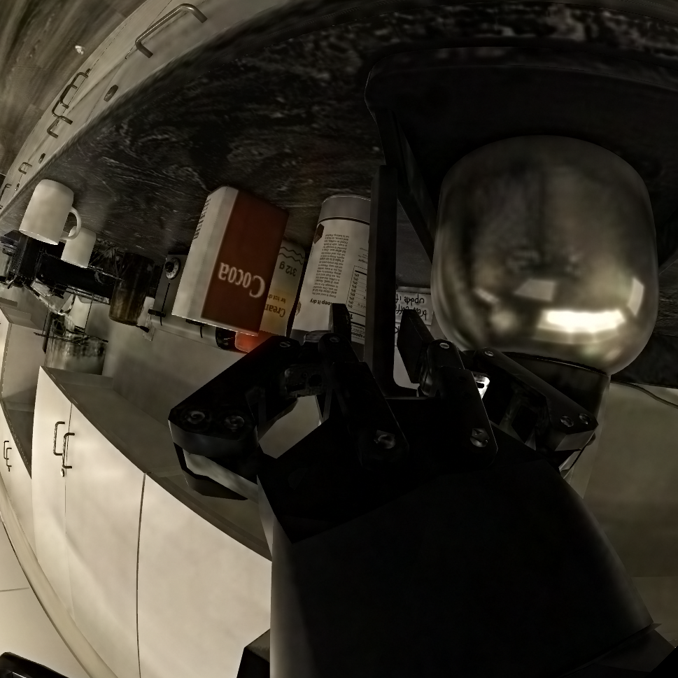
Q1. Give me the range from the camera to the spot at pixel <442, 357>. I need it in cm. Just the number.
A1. 12.4

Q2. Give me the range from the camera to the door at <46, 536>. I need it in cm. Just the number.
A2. 75.9

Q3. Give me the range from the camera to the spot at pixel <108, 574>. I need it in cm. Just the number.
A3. 55.9

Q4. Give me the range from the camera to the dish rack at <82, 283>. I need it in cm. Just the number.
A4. 93.4

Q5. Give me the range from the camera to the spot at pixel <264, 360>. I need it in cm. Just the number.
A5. 11.0

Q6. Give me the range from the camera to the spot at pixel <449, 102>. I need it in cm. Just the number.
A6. 13.7

